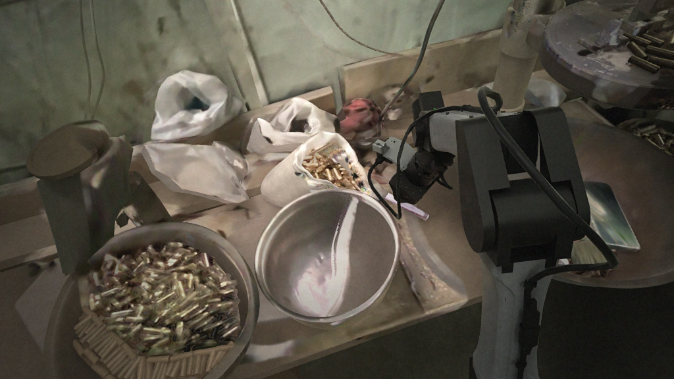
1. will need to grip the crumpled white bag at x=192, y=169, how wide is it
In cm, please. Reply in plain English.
Something like 10.3 cm.
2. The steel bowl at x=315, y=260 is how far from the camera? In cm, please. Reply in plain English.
That's 74.6 cm.
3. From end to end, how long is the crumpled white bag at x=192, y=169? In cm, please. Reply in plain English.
It's 19.8 cm long.
